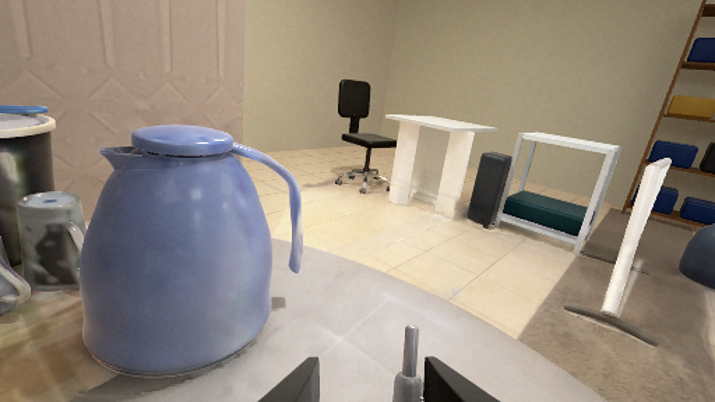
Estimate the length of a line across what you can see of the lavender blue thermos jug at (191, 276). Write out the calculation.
Physical size ≈ 15.8 cm
Edges: (187, 155), (195, 372)
Size in the image = √((195 − 187)² + (372 − 155)²) = 217 px
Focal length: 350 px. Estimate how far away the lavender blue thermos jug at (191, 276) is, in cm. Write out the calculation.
Distance = focal length × physical size ÷ size in the image = 350 × 15.8 ÷ 217 = 25.5 cm
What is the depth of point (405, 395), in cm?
10.0
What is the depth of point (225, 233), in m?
0.251
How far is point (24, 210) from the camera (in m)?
0.306
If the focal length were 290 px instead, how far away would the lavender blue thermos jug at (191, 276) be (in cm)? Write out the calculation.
Distance = focal length × physical size ÷ size in the image = 290 × 15.8 ÷ 217 = 21.1 cm
